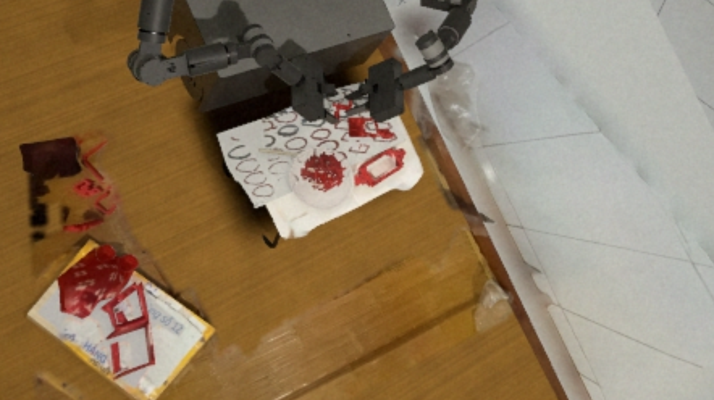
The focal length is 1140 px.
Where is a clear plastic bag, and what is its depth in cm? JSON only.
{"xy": [457, 125], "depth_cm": 400.6}
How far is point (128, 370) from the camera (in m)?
2.872
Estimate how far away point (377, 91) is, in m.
3.013
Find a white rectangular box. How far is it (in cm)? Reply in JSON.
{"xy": [168, 333], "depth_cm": 298.6}
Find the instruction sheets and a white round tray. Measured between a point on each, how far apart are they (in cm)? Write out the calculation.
Instruction sheets: pixel (291, 128), depth: about 311.4 cm
White round tray: pixel (335, 195), depth: about 309.9 cm
Offset across the image: about 22.0 cm
Depth offset = 311.4 - 309.9 = 1.5 cm
Total distance = sqrt(offset across the image^2 + depth offset^2) = sqrt(22.0^2 + 1.5^2) = 22.1 cm
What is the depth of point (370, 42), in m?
3.305
